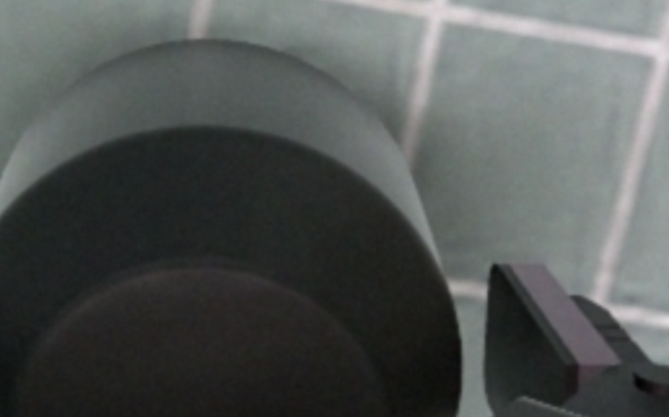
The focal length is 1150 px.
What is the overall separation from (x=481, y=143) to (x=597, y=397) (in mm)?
80

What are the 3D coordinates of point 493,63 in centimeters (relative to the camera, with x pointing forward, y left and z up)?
(19.6, -2.7, 2.5)

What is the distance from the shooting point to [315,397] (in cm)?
13.7

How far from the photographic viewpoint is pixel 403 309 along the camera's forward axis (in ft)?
0.469

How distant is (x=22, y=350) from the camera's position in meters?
0.133

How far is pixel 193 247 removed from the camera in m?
0.132

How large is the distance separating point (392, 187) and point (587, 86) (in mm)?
57

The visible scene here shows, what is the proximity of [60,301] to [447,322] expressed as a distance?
0.164 ft

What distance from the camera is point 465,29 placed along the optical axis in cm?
19.3

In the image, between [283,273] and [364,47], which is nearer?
[283,273]

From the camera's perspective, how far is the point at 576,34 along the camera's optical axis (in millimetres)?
196

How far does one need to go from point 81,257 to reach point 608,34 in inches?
4.09

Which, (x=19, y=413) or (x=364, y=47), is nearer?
(x=19, y=413)

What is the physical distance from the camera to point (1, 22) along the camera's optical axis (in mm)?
185

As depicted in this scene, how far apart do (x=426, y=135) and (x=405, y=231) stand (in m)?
0.053

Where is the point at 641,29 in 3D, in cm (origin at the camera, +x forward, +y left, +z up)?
(19.6, -5.1, 3.0)

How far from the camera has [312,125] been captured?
15.6cm

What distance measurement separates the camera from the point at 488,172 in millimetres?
201

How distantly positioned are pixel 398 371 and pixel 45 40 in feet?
0.285

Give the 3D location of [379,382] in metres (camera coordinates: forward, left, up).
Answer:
(0.137, -0.005, -0.020)
